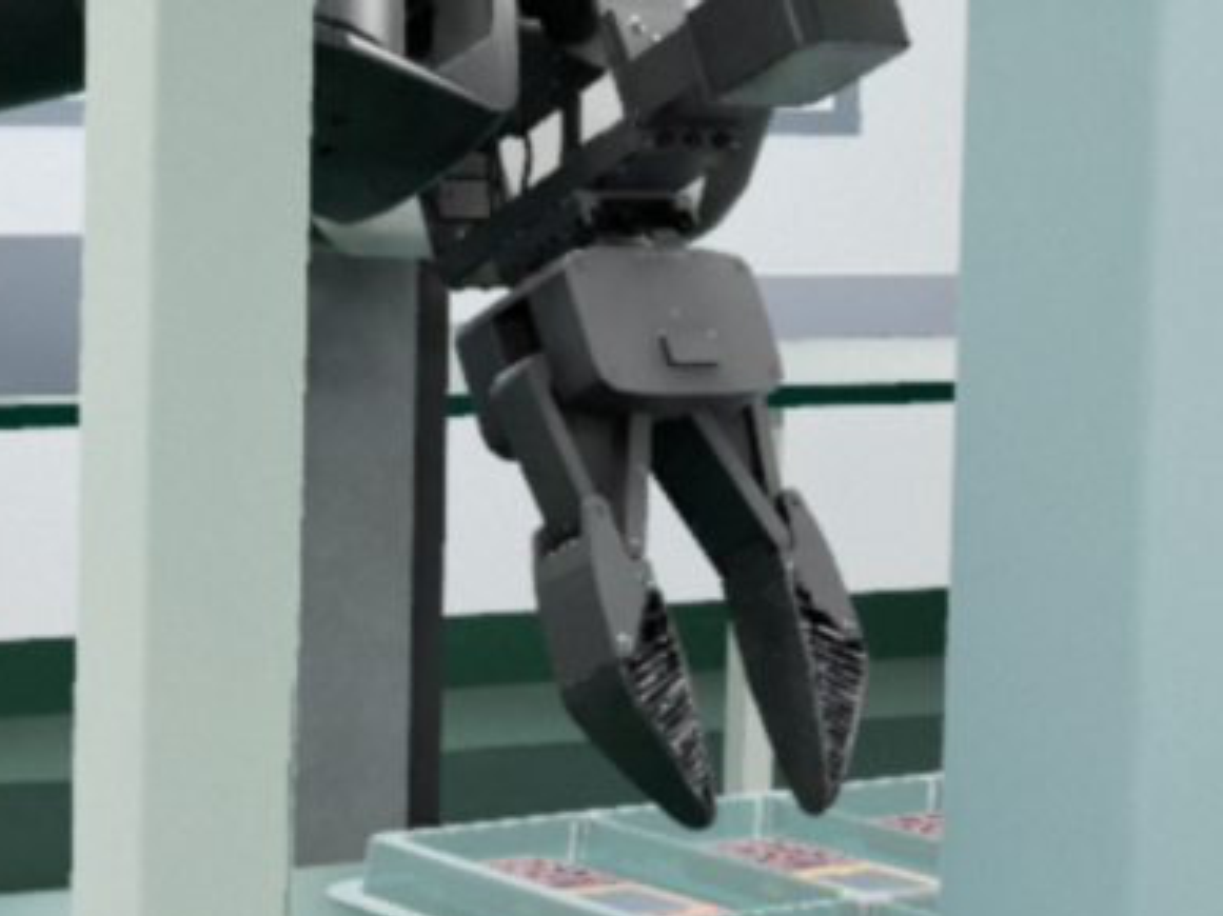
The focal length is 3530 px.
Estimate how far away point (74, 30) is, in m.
1.050
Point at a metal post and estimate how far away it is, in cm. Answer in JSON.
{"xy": [169, 892], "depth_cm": 85.6}
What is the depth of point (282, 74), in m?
0.843
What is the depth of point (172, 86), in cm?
83.0
